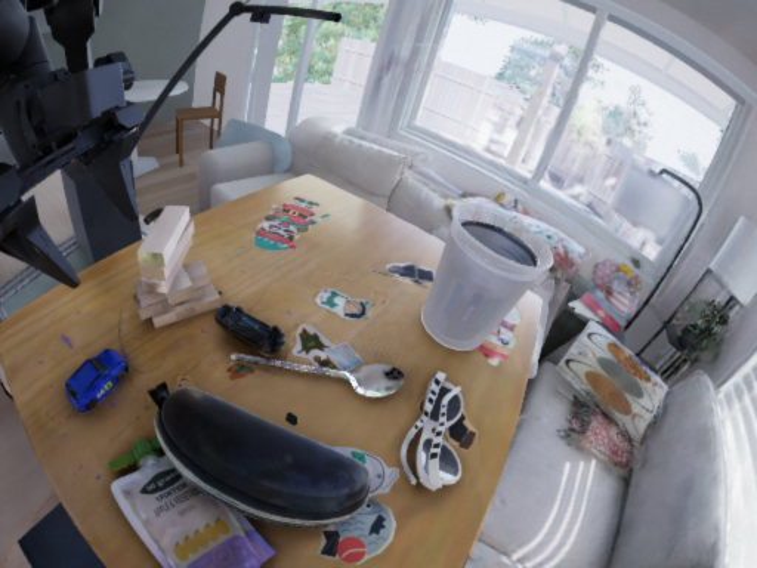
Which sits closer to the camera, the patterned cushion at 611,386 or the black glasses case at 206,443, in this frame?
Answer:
The black glasses case
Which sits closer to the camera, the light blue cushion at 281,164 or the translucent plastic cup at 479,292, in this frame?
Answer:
The translucent plastic cup
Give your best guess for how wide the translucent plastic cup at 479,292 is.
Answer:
Approximately 0.096 m
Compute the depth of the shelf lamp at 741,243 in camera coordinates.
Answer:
Approximately 0.796 m
